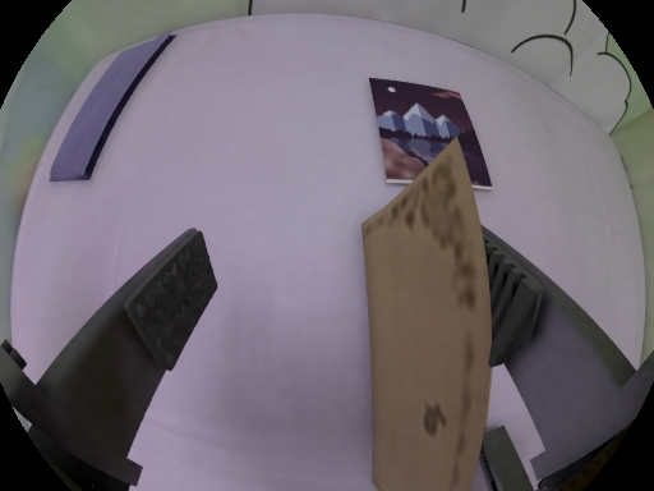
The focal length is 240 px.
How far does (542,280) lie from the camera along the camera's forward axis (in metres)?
0.04

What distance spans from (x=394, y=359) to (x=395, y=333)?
0.54 inches

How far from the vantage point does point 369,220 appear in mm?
131

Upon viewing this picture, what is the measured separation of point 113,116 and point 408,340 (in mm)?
320

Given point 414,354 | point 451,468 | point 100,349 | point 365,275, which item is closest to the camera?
point 100,349

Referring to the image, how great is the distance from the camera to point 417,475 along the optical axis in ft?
0.22

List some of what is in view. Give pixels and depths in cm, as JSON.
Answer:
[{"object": "tan rectangular paper", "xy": [410, 234], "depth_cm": 9.1}, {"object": "flat purple rectangle", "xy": [96, 119], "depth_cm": 14.9}]

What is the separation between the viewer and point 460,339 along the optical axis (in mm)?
59

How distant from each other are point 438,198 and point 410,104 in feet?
0.47

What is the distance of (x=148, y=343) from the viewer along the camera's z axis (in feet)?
0.14

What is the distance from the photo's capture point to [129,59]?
17.1 cm

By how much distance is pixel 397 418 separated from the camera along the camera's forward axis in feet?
0.31

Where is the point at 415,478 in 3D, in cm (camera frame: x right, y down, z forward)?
(3.9, 10.3, 6.8)

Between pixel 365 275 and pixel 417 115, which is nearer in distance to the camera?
pixel 365 275

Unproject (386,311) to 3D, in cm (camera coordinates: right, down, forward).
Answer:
(2.9, 3.2, 11.3)

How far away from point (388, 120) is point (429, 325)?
148 mm

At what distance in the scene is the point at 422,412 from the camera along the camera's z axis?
7.5 cm

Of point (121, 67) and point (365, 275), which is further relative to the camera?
point (121, 67)
